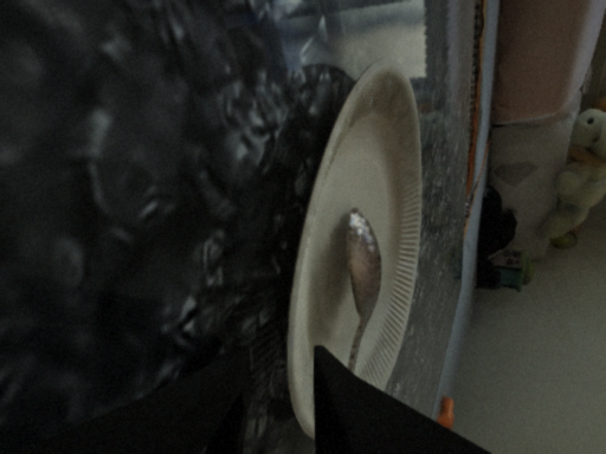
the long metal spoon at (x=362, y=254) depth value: 16.8 centimetres.
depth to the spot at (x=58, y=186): 6.7 centimetres.
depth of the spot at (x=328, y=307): 17.8 centimetres.
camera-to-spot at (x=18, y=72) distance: 6.0 centimetres.
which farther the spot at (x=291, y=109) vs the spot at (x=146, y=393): The spot at (x=291, y=109).
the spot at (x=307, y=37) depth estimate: 13.4 centimetres.
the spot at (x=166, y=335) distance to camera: 9.4 centimetres.
